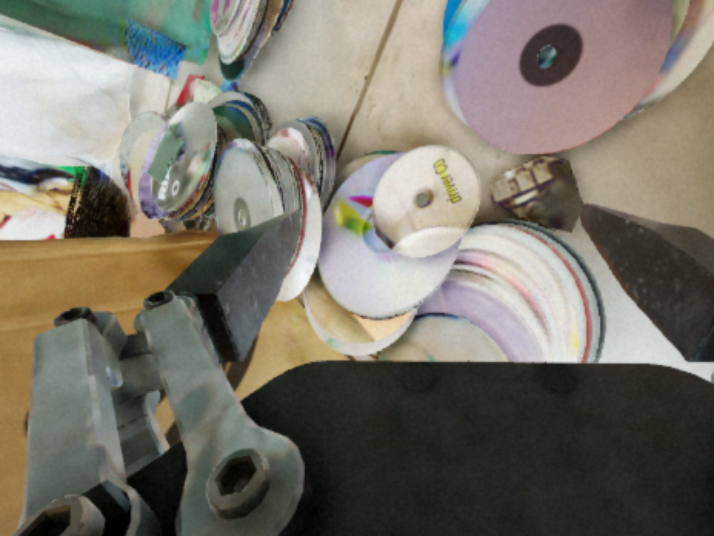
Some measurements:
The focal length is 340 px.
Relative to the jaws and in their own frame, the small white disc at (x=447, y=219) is 1 inch to the right, 2 inches down and 3 inches forward.
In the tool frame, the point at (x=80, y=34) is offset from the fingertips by 12 inches to the left, 2 inches up and 9 inches forward.
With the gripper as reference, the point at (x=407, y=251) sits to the left.
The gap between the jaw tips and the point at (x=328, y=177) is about 7 inches.
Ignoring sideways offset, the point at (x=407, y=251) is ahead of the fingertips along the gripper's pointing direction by 3 inches.
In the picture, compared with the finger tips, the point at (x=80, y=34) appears higher.
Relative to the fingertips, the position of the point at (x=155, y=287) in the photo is lower.
